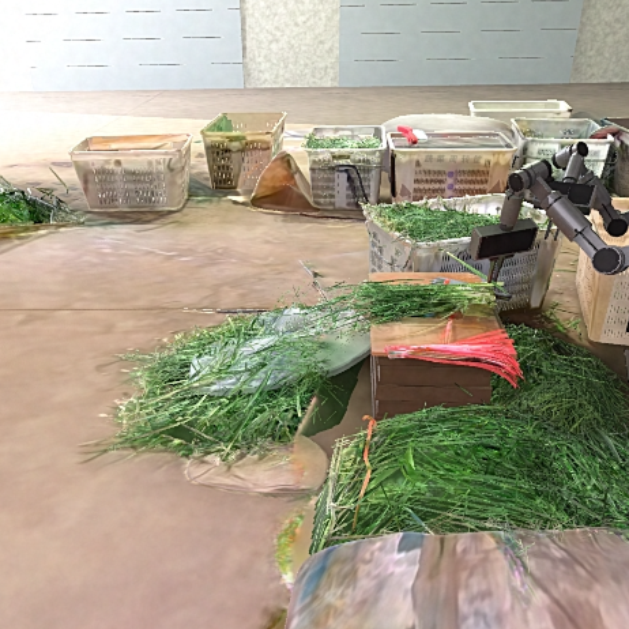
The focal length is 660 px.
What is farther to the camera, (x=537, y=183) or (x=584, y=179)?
(x=584, y=179)

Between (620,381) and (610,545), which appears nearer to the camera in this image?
(610,545)

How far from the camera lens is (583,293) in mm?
2686

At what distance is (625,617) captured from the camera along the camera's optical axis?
1116mm

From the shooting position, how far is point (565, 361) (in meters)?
2.138

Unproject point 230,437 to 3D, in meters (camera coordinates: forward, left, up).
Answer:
(1.884, 0.242, -0.356)

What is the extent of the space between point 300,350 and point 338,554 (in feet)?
2.729

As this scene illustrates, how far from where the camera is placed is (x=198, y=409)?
1936 mm

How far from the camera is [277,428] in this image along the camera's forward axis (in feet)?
6.225

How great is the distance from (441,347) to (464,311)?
284mm

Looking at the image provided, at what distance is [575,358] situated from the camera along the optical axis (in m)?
2.130

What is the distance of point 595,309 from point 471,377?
804 mm

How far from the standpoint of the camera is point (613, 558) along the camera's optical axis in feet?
4.016

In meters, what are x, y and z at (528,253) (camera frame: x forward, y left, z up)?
(2.544, -0.798, 0.222)

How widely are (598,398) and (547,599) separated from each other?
3.273ft

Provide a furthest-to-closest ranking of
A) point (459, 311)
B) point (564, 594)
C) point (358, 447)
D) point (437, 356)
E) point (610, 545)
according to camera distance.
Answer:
point (459, 311) > point (437, 356) > point (358, 447) > point (610, 545) > point (564, 594)

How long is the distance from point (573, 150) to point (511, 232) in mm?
537

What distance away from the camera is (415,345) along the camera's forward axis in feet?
5.990

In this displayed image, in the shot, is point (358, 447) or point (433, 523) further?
point (358, 447)

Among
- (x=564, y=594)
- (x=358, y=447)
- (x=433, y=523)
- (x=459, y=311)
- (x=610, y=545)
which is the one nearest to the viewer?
(x=564, y=594)

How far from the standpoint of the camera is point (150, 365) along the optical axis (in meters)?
2.267

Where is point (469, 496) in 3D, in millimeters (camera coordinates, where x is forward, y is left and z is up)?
(1395, -326, -385)

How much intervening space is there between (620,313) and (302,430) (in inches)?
48.80
